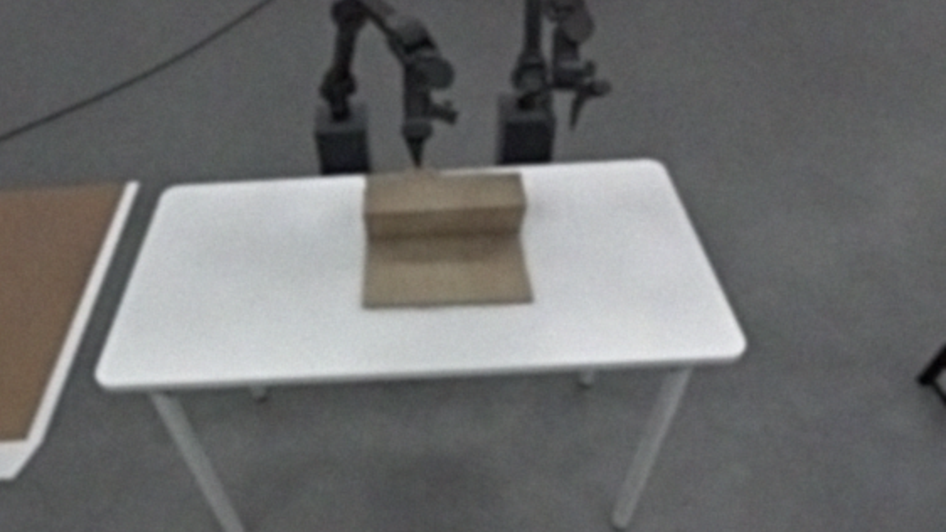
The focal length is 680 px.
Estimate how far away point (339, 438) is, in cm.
206.8
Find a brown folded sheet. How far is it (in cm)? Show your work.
Location: (477, 226)
Edges: (365, 236), (521, 231)
Size in pixels = sqrt((521 - 365)**2 + (236 - 231)**2) = 156 px
Actual size ~ 33.4 cm
Depth = focal length * actual size / size in pixels = 680 * 33.4 / 156 = 145.6 cm
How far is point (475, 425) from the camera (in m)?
2.076
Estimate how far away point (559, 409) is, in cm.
209.8
